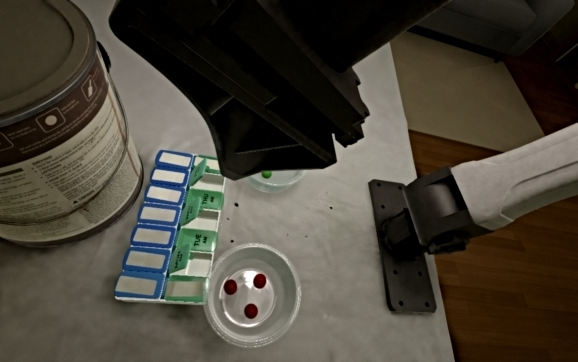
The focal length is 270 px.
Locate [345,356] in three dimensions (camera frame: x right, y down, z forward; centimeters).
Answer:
(6.7, 20.7, 32.1)

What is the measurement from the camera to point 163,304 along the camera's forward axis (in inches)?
11.85

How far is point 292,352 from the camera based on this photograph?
1.015ft

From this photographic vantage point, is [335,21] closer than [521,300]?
Yes

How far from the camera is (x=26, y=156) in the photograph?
0.19 m

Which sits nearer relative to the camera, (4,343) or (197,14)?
(197,14)

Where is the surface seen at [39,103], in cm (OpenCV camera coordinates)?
(-15.9, -5.0, 17.4)

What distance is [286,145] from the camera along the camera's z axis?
125mm

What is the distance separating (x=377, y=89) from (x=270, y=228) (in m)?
0.41

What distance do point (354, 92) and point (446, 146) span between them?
6.283 ft

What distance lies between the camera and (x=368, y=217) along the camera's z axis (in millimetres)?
427

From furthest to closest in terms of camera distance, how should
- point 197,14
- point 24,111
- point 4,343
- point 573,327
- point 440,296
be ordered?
point 573,327
point 440,296
point 4,343
point 24,111
point 197,14

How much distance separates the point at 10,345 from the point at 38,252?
0.09m

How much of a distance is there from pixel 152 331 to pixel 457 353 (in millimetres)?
1287

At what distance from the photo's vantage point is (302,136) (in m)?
0.11

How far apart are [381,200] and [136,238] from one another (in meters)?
0.35

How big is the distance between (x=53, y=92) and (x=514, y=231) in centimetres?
199.0

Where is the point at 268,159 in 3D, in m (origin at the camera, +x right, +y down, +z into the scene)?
(-0.012, -0.012, 0.160)

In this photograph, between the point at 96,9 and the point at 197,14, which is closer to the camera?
the point at 197,14

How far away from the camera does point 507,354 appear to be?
1.16m

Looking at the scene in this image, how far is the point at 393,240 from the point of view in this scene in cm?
37.9

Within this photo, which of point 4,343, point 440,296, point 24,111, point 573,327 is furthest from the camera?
point 573,327

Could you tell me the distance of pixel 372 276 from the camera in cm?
37.8
